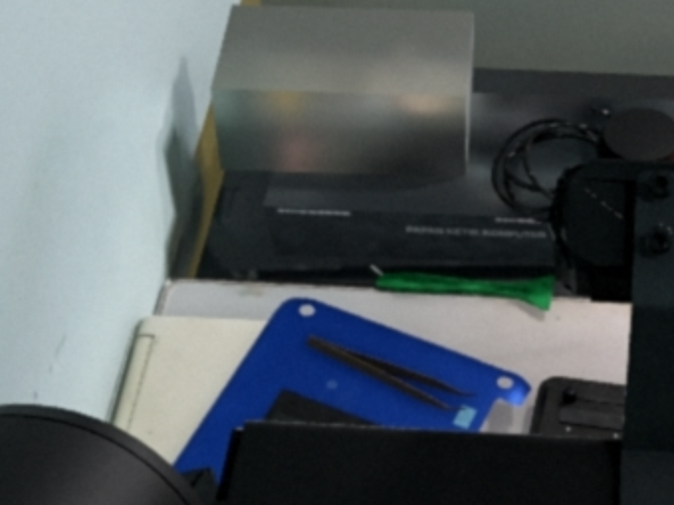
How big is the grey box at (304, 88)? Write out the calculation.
Real span ~ 17.6 cm
Edges: (210, 86), (471, 94)
Span in the image = sqrt((471 - 210)**2 + (94 - 86)**2) = 261 px
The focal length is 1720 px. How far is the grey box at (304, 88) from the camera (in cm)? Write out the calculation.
Distance from the camera = focal length * real span / span in the image = 1720 * 17.6 / 261 = 116.0 cm
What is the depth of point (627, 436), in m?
0.444
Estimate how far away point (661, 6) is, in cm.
148.0
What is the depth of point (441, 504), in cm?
43.7
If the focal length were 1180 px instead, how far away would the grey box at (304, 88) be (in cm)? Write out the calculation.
Distance from the camera = focal length * real span / span in the image = 1180 * 17.6 / 261 = 79.6 cm
